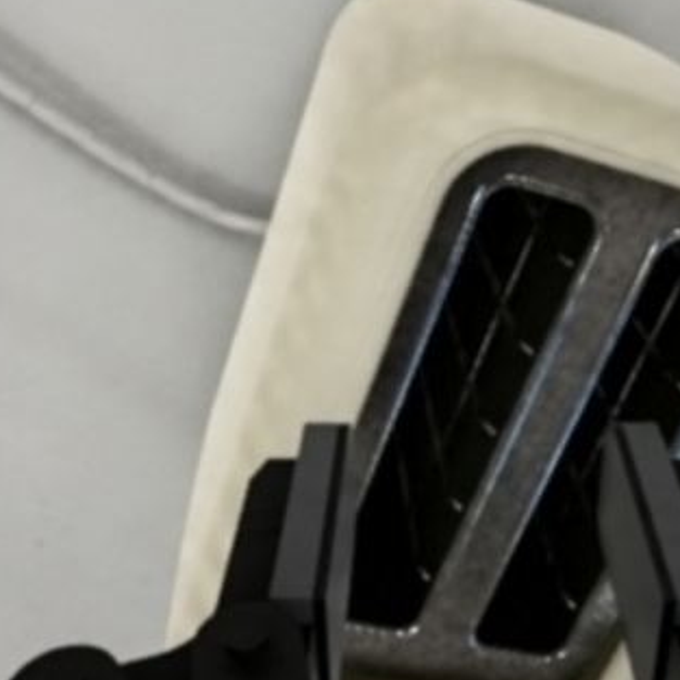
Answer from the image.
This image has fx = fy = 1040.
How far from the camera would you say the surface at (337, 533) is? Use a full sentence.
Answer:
Relative to the camera, the surface at (337, 533) sits at a depth of 13.6 cm.
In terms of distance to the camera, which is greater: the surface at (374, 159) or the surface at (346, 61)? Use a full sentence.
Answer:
Depth comparison of the surface at (374, 159) and the surface at (346, 61): the farther is the surface at (346, 61).
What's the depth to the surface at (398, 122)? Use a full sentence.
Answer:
In camera coordinates, the surface at (398, 122) has a depth of 20.6 cm.
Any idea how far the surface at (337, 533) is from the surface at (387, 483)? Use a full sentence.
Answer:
The 3D distance between the surface at (337, 533) and the surface at (387, 483) comes to 20.4 cm.
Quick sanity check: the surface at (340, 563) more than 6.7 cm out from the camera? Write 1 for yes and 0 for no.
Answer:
1
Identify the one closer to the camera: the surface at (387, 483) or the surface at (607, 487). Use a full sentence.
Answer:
Weighing the surface at (387, 483) against the surface at (607, 487) for camera distance, the nearer is the surface at (607, 487).
